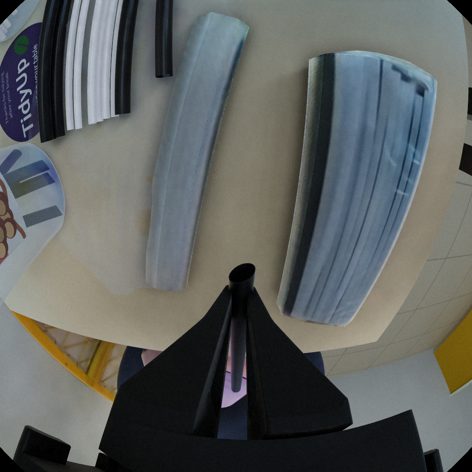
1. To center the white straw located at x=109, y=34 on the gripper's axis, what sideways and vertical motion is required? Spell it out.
Ninety-one millimetres left; one hundred fifty-seven millimetres up.
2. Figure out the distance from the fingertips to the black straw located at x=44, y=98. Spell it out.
One hundred ninety-five millimetres.
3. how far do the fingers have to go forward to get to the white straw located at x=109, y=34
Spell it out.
Fifty-eight millimetres.
